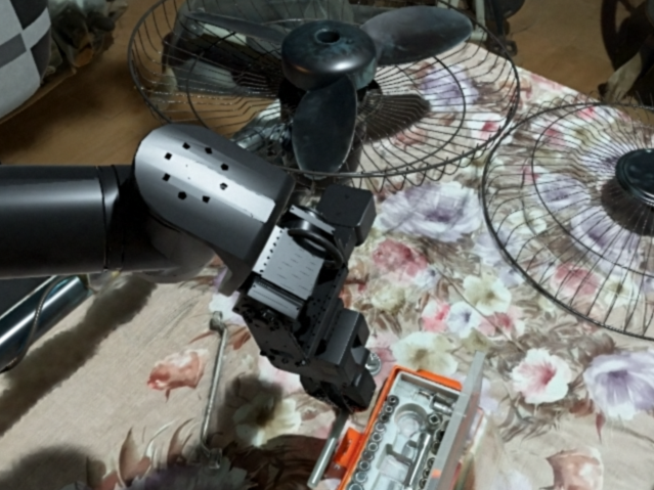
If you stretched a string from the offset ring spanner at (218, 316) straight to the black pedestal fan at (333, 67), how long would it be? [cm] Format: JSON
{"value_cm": 34.7}
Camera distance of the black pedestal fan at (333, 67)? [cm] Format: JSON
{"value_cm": 92.6}
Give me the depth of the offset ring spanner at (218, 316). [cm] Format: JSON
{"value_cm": 92.0}
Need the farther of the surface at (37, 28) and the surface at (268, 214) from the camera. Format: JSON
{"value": "surface at (37, 28)"}
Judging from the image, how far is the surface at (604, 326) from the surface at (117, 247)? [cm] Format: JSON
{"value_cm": 65.6}
